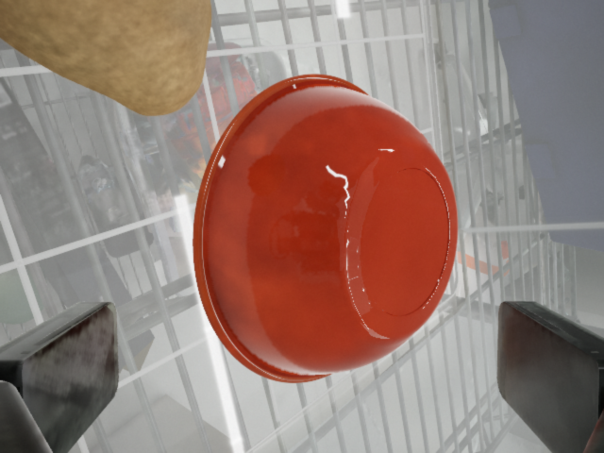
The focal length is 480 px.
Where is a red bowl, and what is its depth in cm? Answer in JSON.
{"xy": [369, 253], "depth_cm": 19.6}
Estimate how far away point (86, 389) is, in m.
0.092
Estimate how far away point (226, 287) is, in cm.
19.9
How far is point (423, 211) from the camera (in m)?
0.220
